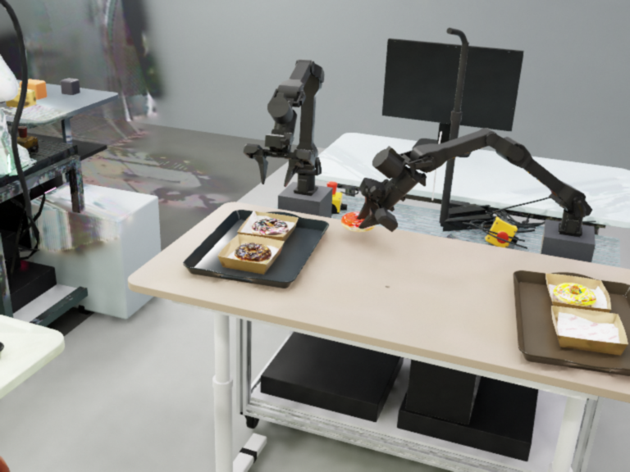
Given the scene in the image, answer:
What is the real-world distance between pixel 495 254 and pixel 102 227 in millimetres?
1788

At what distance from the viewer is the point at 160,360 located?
3.005m

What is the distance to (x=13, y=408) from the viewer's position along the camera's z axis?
2.690m

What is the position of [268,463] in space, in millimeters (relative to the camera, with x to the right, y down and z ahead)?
(-158, 778, 2474)

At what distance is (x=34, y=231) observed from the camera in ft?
10.326

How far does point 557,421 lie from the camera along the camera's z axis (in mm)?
2499

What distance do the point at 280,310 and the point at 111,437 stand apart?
4.103 feet

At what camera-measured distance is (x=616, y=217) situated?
241.6 cm

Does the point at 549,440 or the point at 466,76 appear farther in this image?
the point at 466,76

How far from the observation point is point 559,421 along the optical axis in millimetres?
2499

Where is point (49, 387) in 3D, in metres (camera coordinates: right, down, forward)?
(-1.032, 0.589, 2.815)

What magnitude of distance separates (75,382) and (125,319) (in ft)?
1.599

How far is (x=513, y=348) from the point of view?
5.015 ft

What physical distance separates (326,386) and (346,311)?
36.72 inches

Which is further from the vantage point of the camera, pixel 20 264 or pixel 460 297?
pixel 20 264

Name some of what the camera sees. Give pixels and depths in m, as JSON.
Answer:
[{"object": "red glazed donut", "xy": [349, 220], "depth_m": 1.975}, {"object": "brown cardboard box", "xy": [257, 268], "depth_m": 1.782}]

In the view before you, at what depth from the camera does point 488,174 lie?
276.7 cm

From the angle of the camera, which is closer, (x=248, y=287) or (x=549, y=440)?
(x=248, y=287)
